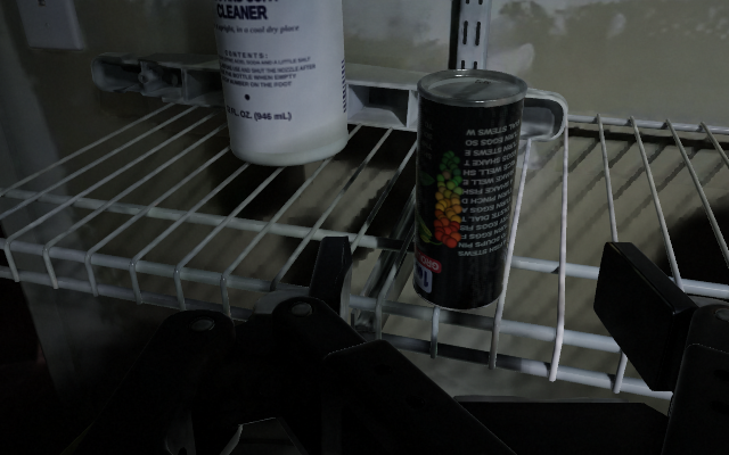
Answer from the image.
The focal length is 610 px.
Input: Is it the spot at pixel [122, 361] or the white bottle at [265, 59] that's farther from the camera?
Output: spot at pixel [122, 361]
Input: nearer the camera? the plastic strip at [185, 80] or the black can at [456, 102]
Output: black can
Input: Find the distance between the spot at pixel [400, 246] and the camera. Give it in cm. Round it. Just the number.
Output: 31
Input: Distance of the spot at pixel [322, 408] from camera < 22 centimeters?
Output: yes
Input: How far back from the lens is the spot at pixel [684, 16]? Give it in cm. Round it. Just the number.
Output: 47
Input: depth check: the spot at pixel [581, 80] beyond the spot at pixel [67, 387]?
Output: no
Input: What's the camera depth reading for the spot at pixel [422, 278]? Give it in cm. Round it. Just the number.
Output: 26
